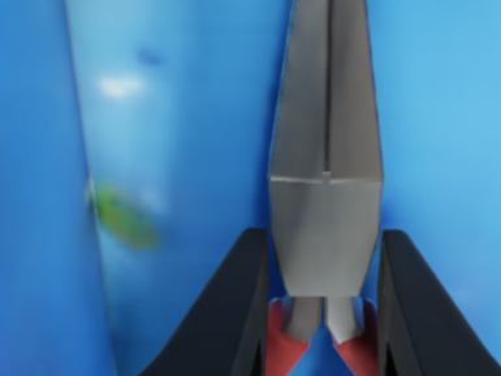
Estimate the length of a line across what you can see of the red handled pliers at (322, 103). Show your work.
Real size ≈ 1.2 cm
Edge pixels: (277, 103), (377, 105)
Size in pixels = √((377 - 277)² + (105 - 103)²) = 100 px
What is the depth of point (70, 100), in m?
0.12
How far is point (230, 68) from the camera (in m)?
0.12
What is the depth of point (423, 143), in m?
0.13
